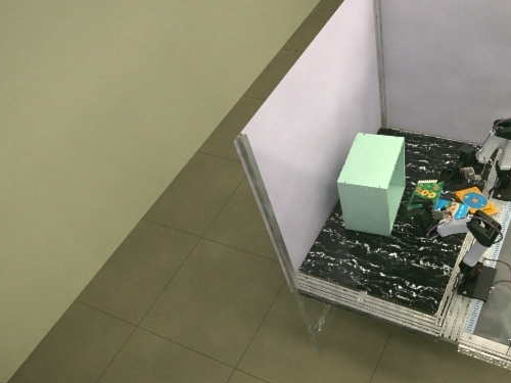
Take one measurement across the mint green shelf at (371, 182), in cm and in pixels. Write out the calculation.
Real span ~ 48.5 cm
Opposite edges: (366, 231), (376, 134)
Apparent span = sqrt((376 - 366)**2 + (231 - 134)**2) = 98 px
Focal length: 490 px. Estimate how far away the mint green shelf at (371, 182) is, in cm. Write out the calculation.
Depth = focal length * real span / apparent span = 490 * 48.5 / 98 = 242.5 cm
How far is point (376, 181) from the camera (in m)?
2.257
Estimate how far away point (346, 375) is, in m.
2.890
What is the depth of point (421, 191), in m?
2.387
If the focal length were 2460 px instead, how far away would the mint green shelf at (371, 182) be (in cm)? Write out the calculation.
Depth = focal length * real span / apparent span = 2460 * 48.5 / 98 = 1217.4 cm
